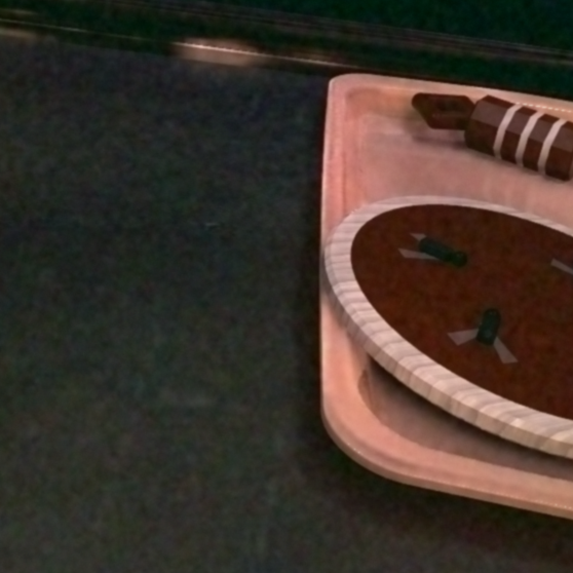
**Question:** Give me the direct distance from the brown striped cylinder located at [558, 159] to the disc located at [400, 275].
**Answer:** The distance is about 115 mm.

**Question:** Tell me the distance from the viewpoint to the surface at [203, 213].
**Answer:** Looks like 265 mm.

**Question:** the depth at the disc located at [400, 275]?
**Answer:** Depth: 217 mm.

**Question:** I'd like to know the distance between the surface at [394, 558] and the surface at [177, 360].
**Answer:** The distance is about 66 mm.

**Question:** Along the viewing direction, how far away is the brown striped cylinder located at [558, 159]?
**Answer:** That's 305 mm.

**Question:** From the camera, how far is the surface at [109, 488]?
**Answer:** Maybe 170 mm.

**Question:** Where along the depth axis is the surface at [177, 360], counting from the camera?
**Answer:** Estimated at 205 mm.

